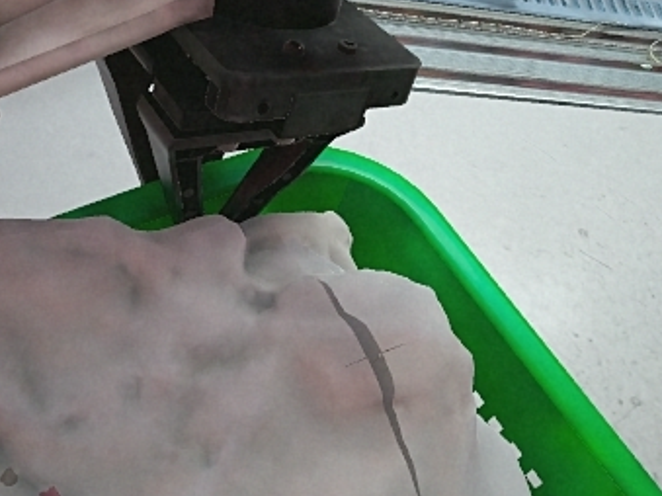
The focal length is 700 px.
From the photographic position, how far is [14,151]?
0.368m

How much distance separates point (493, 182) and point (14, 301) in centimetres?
29.0

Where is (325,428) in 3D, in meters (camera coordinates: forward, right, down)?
(0.181, 0.000, 0.043)

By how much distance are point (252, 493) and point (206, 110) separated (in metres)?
0.096

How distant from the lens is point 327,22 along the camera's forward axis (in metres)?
0.197

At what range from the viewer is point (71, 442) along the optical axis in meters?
0.184

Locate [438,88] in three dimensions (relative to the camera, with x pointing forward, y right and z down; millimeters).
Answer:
(448, 73, -108)

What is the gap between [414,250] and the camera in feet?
0.862

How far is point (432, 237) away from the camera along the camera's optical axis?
25.6 cm

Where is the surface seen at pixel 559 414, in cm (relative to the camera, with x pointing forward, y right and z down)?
(23.1, 7.6, 5.2)

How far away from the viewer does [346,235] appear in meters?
0.249

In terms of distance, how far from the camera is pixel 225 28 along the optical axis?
0.178 meters

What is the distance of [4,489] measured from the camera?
17.9 centimetres

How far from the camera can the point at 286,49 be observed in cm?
17.6
